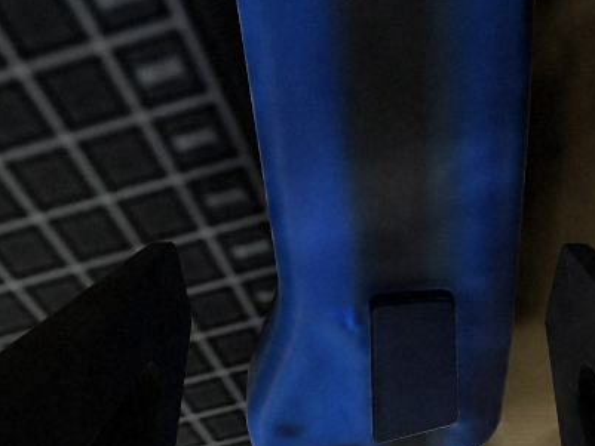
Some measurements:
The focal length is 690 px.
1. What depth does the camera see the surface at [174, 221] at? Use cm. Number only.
9.9
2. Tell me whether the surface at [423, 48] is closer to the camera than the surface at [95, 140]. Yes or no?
yes
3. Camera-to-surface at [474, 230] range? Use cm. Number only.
8.3
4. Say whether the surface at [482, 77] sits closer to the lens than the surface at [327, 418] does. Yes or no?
yes
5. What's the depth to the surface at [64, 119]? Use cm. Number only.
8.8
